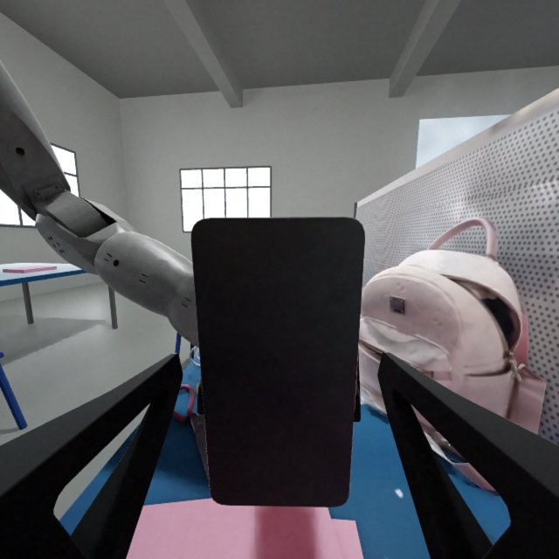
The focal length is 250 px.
Comparing how far the black phone at column 260, row 452 and the pink sheet at column 349, row 537 are from the camera, the farther is the pink sheet.
Between the spot at column 359, row 278 and the spot at column 472, row 537, the one closer to the camera is the spot at column 472, row 537.
The spot at column 130, row 297 has a depth from the camera of 38.3 centimetres.
Given the spot at column 329, row 510 and the spot at column 206, row 364, the farther one from the lens is the spot at column 329, row 510.
The depth at the spot at column 463, row 383 is 35.2 centimetres.
Relative to the camera, the spot at column 80, row 534 sits at a depth of 7.5 centimetres.
